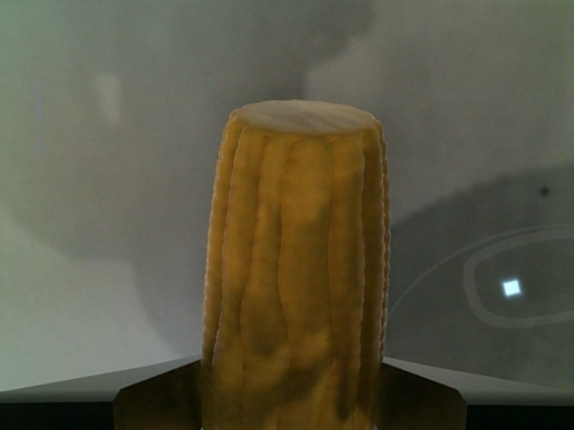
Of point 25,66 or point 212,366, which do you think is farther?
point 25,66

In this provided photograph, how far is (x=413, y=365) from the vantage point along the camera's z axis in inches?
5.67

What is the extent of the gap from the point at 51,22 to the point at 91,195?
2.39 inches

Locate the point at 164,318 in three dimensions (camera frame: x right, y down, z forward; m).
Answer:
(-0.051, 0.043, 0.223)

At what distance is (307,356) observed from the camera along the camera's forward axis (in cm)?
12.9

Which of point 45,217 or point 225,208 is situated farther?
point 45,217

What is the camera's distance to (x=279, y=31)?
17.3 centimetres

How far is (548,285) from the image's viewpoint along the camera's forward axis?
0.21 meters

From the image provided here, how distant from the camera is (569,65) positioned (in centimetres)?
17.7

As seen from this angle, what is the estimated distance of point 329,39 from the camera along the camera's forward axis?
0.571ft

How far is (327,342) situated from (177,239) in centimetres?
9.6

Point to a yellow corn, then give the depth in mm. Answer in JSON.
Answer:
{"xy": [287, 178], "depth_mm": 116}

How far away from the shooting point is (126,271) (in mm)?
214

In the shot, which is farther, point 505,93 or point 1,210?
point 1,210

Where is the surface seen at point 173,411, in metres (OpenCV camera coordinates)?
(-0.029, 0.050, 0.137)

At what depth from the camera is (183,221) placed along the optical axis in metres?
0.20

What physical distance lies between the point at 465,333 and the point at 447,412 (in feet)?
0.40

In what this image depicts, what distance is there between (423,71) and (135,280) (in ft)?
0.44
